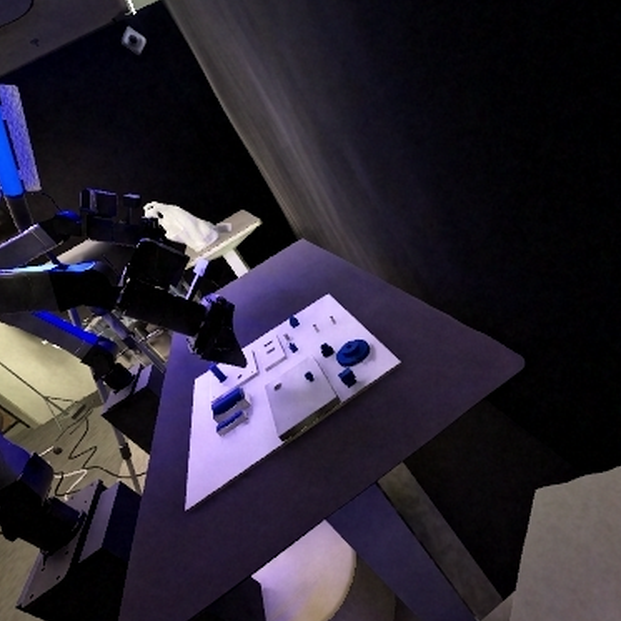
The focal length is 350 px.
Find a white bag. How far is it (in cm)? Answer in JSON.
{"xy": [195, 237], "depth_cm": 234.0}
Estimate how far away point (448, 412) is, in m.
0.440
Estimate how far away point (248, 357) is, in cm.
78.5
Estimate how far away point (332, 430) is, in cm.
50.7
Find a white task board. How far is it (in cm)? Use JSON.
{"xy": [270, 370], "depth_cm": 71.1}
